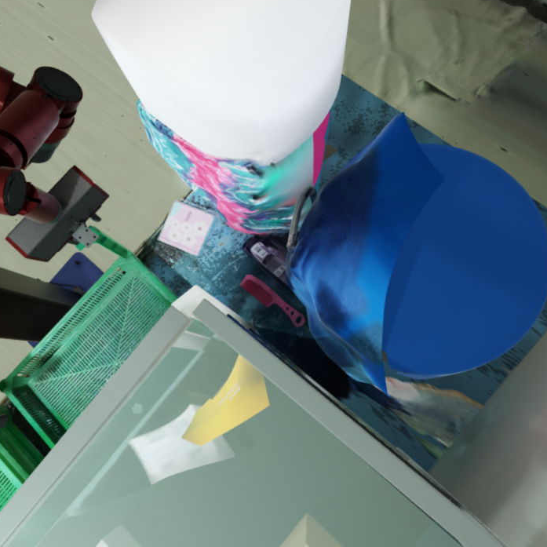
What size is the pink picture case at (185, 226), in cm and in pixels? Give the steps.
True span ≈ 10.9 cm
Opposite edges: (166, 219), (207, 236)
Span in the image = √((207 - 166)² + (236 - 219)²) = 44 px
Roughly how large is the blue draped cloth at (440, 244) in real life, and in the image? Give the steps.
True span ≈ 41.5 cm
Opposite edges: (328, 356), (510, 175)
Span in the image = √((510 - 328)² + (356 - 175)²) = 257 px
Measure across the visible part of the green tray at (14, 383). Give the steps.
True span ≈ 41.3 cm
Opposite edges: (24, 417), (157, 277)
Span in the image = √((157 - 24)² + (417 - 277)²) = 193 px
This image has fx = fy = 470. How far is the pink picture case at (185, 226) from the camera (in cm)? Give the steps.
Distance from the camera = focal length · true span / span in the image = 470 · 10.9 / 44 = 116.4 cm
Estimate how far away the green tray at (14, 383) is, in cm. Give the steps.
Distance from the camera = focal length · true span / span in the image = 470 · 41.3 / 193 = 100.6 cm
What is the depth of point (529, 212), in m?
0.708
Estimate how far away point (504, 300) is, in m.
0.683
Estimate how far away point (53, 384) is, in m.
1.085
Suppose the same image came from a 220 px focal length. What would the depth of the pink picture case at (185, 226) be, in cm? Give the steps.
Distance from the camera = focal length · true span / span in the image = 220 · 10.9 / 44 = 54.5 cm
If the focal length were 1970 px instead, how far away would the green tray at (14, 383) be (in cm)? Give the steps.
Distance from the camera = focal length · true span / span in the image = 1970 · 41.3 / 193 = 421.6 cm
